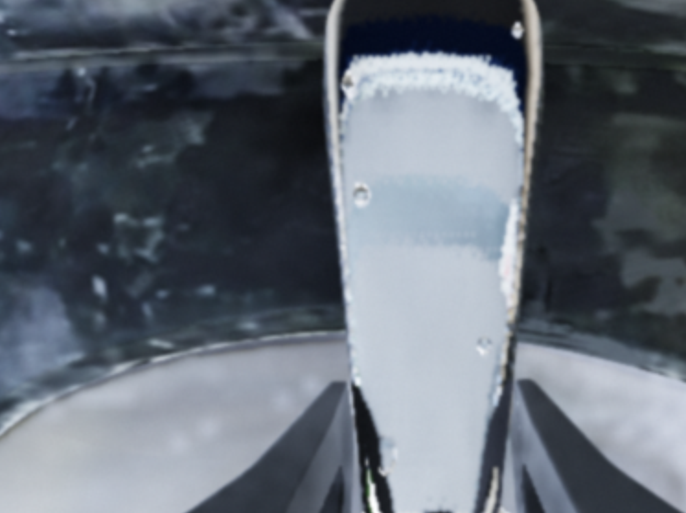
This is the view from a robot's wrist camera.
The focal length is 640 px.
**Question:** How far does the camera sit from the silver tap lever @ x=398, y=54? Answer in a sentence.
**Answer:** The depth is 12.3 cm.

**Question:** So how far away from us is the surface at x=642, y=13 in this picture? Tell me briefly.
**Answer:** Somewhere near 21.7 cm.

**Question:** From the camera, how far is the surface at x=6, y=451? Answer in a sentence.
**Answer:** The depth is 27.9 cm.

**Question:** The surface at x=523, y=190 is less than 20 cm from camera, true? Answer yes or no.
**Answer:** yes

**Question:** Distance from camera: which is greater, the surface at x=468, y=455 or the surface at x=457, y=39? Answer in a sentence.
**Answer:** It's the surface at x=457, y=39.

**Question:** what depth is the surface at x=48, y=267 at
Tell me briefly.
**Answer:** 26.1 cm, roughly.

